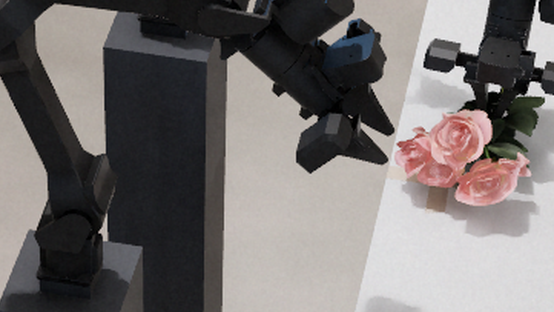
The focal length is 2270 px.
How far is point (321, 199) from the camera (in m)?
3.89
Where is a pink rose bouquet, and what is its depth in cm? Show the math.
Pixel: (436, 145)
Endpoints: (412, 132), (523, 152)
Apparent span = √((523 − 412)² + (152 − 132)²) = 113 px
Physical span ≈ 14.1 cm
Depth = focal length × physical span / apparent span = 2270 × 14.1 / 113 = 283.2 cm
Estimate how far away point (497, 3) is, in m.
2.78
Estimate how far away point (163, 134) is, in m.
3.08
